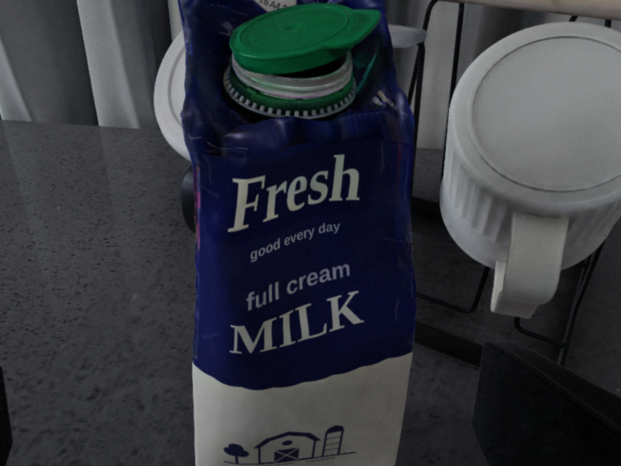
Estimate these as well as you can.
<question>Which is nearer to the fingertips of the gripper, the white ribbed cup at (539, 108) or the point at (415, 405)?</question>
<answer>The white ribbed cup at (539, 108)</answer>
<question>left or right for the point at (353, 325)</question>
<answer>Right</answer>
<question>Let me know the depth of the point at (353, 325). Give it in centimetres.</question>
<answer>~16.1 cm</answer>
